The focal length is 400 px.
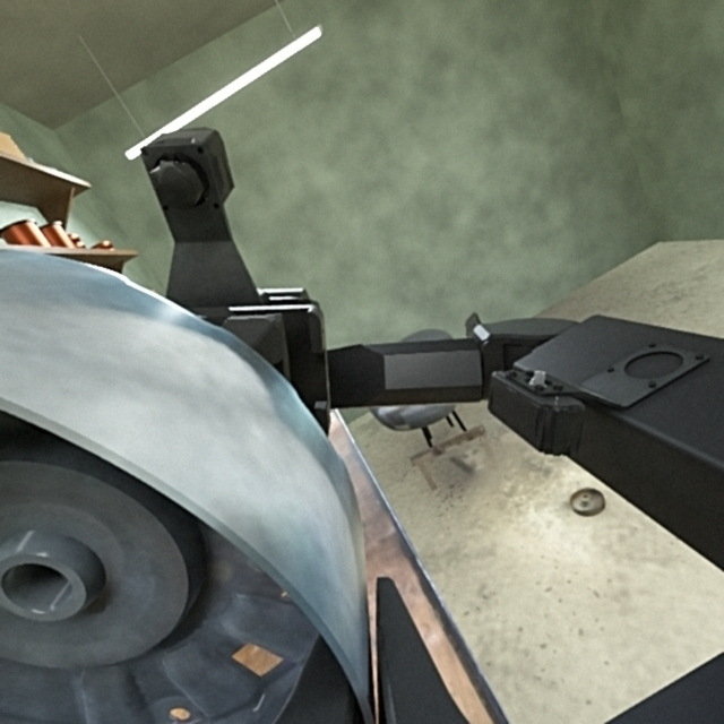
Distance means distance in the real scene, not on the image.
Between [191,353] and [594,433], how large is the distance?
0.374 m

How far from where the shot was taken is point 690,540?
0.978 feet

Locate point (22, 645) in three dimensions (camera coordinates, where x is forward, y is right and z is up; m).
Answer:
(0.095, -0.081, -0.067)

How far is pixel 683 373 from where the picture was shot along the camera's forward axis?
0.302m

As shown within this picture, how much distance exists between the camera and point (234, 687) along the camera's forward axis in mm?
111

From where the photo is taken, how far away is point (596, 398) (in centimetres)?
29.6

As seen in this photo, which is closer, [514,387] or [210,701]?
[210,701]

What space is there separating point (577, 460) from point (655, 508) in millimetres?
100

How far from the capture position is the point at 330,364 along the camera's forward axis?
0.570m

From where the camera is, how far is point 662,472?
28.4 cm

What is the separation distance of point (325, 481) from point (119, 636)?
7.4 cm

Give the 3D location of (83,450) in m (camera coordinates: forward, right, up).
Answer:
(0.082, -0.057, -0.018)

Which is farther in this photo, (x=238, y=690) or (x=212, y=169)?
(x=212, y=169)

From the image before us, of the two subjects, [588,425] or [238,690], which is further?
[588,425]

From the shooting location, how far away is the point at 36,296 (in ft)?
0.171

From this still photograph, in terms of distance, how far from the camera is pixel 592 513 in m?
1.616

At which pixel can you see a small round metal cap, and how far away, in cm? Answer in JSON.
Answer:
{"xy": [589, 502], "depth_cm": 164.0}
